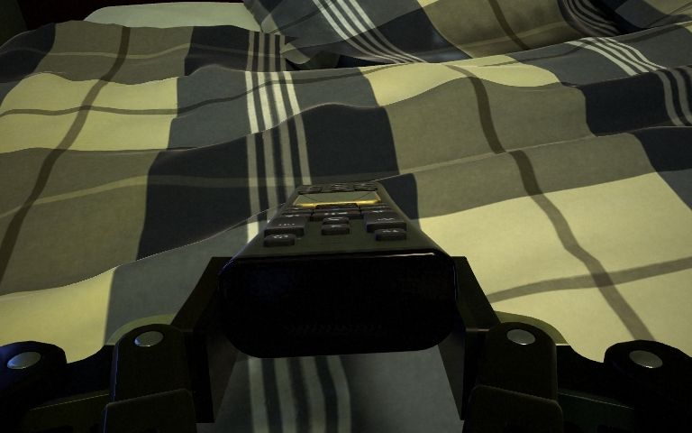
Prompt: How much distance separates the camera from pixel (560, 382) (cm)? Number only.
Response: 8.8

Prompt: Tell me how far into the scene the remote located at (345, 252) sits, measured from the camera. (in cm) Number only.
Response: 11.2

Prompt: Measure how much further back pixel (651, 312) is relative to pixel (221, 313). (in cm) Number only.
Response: 13.3

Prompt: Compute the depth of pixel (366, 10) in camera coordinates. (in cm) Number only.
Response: 62.1

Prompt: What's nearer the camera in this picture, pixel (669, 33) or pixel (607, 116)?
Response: pixel (607, 116)

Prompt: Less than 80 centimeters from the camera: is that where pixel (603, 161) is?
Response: yes

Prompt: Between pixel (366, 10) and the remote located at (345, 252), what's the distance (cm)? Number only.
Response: 56.8

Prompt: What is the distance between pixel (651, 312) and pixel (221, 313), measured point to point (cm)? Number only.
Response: 21.6

